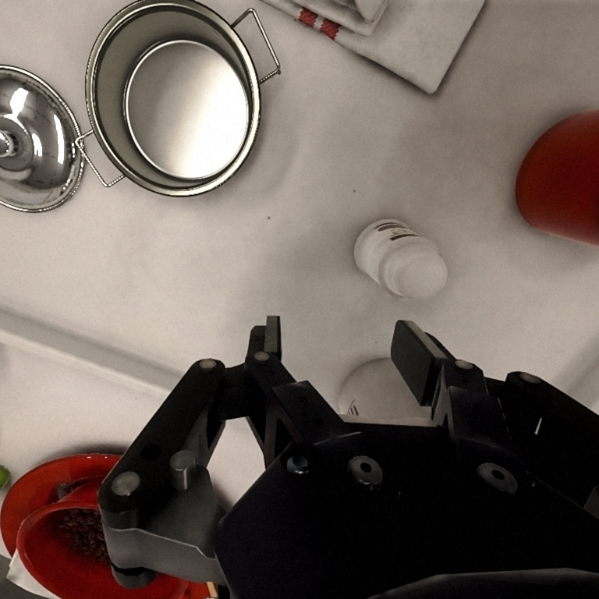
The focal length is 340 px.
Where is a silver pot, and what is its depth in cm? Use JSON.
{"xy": [199, 135], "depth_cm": 23.1}
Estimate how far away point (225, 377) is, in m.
0.116
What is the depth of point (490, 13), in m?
0.204
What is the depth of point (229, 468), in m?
0.354
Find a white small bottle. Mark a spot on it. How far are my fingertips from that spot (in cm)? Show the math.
Where the fingertips would meet: pixel (333, 333), depth ≈ 17.0 cm
White small bottle: pixel (422, 268), depth ≈ 19.1 cm
Ahead = object depth − fingertip depth = 19.1 − 17.0 = 2.1 cm
Right of the fingertips ≈ 5.5 cm
Down from the fingertips ≈ -3.4 cm
Straight-line distance = √(ahead² + right² + down²) = √(2.1² + 5.5² + (-3.4)²) = 6.8 cm
